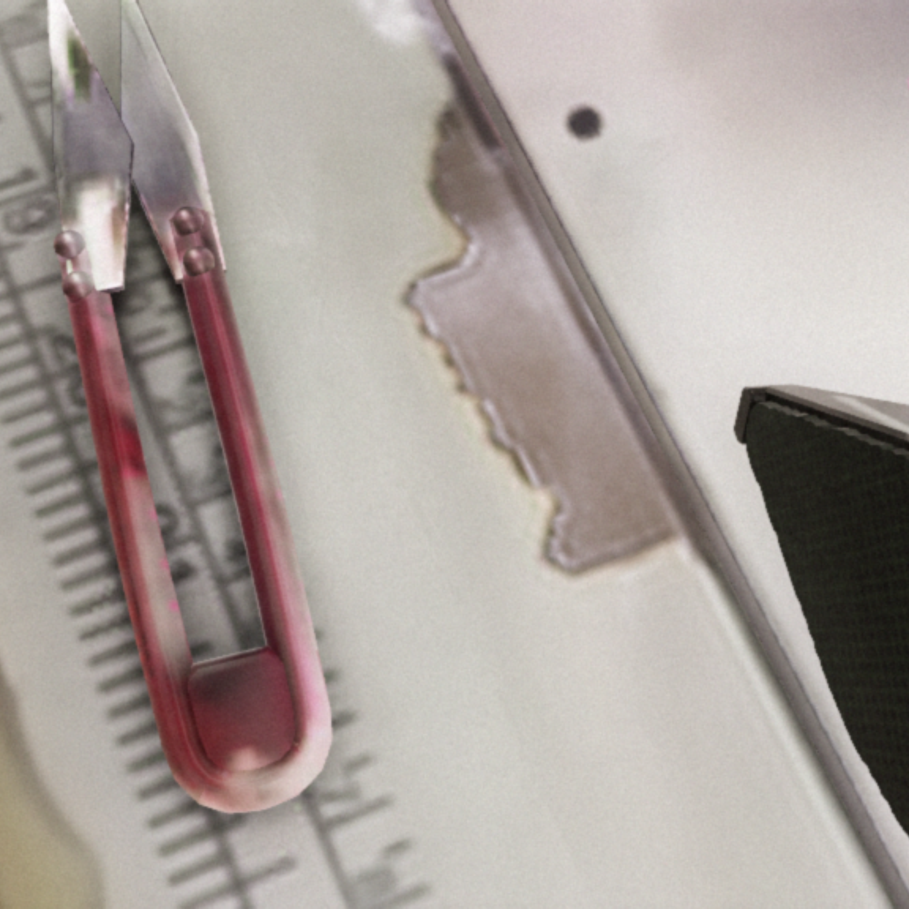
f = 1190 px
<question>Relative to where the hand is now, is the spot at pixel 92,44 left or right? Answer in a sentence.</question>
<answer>It's left for the spot at pixel 92,44.</answer>
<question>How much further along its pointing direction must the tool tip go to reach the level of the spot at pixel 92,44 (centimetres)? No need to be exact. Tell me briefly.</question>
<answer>8 centimetres in the pointing direction.</answer>
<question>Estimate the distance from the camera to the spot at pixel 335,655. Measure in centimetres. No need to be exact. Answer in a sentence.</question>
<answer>The spot at pixel 335,655 sits about 14 centimetres away.</answer>
